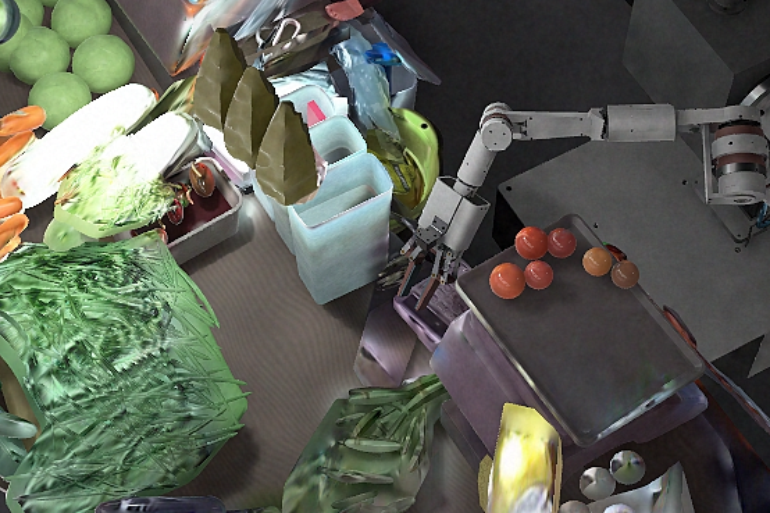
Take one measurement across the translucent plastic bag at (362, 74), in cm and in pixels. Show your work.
Physical size: about 18.0 cm
Opposite edges: (347, 40), (389, 134)
Size in the image = sqrt((389 - 347)^2 + (134 - 40)^2) = 103 px
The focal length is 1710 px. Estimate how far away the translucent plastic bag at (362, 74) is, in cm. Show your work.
Depth = focal length * physical size / size in the image = 1710 * 18.0 / 103 = 298.8 cm
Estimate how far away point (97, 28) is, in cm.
301.8
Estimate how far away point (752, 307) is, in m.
3.395
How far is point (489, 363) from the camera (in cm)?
247.3
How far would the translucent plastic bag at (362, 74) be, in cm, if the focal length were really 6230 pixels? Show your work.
Depth = focal length * physical size / size in the image = 6230 * 18.0 / 103 = 1088.7 cm
